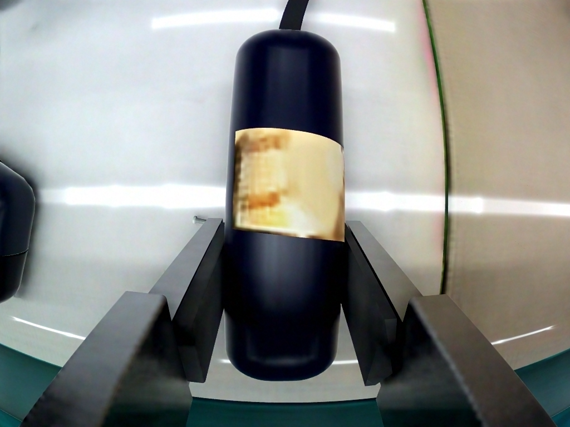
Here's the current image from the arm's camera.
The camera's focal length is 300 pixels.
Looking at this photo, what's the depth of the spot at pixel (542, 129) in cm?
I'd estimate 10.4 centimeters.
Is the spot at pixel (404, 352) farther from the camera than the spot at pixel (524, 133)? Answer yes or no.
no
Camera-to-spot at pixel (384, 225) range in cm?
10.3 centimeters or so.
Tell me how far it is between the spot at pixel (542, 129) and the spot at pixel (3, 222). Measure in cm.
That's roughly 24.3 centimeters.
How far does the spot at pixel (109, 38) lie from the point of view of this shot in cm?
The spot at pixel (109, 38) sits about 9.9 centimeters away.
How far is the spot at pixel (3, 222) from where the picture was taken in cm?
7.7 centimeters or so.
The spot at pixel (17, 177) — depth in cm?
Somewhere near 8.7 centimeters.
